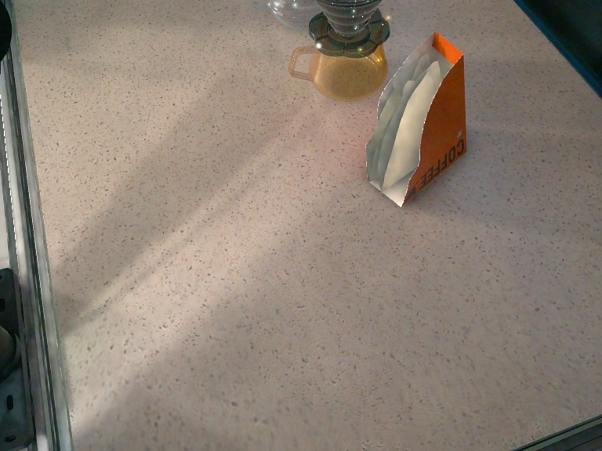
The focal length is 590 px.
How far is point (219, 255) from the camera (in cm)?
65.9
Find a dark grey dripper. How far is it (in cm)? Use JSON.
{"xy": [344, 35], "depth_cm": 69.6}
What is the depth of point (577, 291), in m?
0.608
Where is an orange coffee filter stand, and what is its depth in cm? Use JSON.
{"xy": [451, 142], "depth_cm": 67.7}
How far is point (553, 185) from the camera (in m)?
0.680
